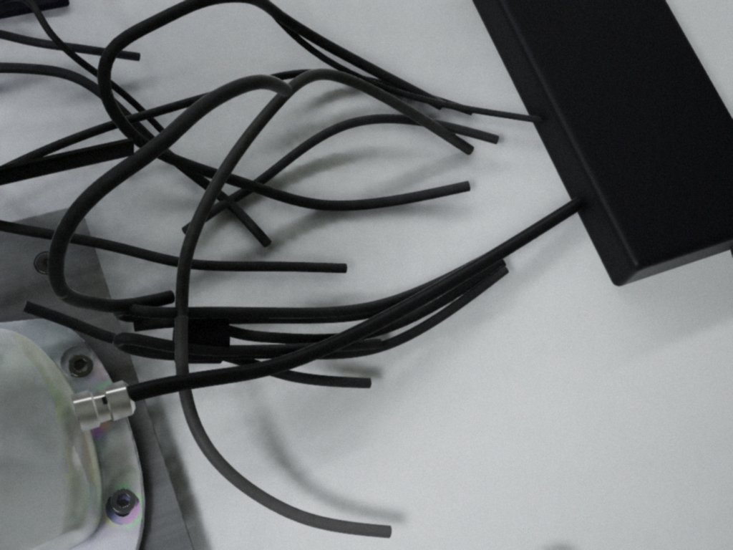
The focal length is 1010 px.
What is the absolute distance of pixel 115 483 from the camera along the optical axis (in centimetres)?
50.7

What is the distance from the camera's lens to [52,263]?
0.41 metres

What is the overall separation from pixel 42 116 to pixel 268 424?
9.04 inches

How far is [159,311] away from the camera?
0.50 meters

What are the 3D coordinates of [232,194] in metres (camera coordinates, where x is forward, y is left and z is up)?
(0.602, 0.080, 0.048)

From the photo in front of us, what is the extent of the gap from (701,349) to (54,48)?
43.7 centimetres

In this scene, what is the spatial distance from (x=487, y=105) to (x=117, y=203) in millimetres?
250

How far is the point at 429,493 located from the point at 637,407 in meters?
0.14

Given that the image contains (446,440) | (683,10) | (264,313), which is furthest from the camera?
(683,10)

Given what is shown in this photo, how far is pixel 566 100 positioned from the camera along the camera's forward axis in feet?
2.10

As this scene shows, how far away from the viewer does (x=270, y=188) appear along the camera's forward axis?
1.936 ft

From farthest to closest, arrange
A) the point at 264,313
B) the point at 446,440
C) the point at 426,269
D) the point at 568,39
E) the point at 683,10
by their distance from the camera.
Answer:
the point at 683,10
the point at 568,39
the point at 426,269
the point at 446,440
the point at 264,313

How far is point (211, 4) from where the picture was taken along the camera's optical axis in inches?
20.43

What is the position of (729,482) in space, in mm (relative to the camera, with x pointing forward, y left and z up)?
(601, -216, -123)

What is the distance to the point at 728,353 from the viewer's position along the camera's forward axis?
63.5 cm

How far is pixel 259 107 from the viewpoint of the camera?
635mm

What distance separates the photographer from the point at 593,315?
2.054 ft

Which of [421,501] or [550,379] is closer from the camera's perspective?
[421,501]

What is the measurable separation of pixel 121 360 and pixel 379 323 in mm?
141

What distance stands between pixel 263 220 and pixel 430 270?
10.5 centimetres

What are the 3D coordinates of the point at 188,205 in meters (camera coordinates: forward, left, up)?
(0.600, 0.106, 0.041)

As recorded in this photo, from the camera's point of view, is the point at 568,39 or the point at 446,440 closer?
the point at 446,440
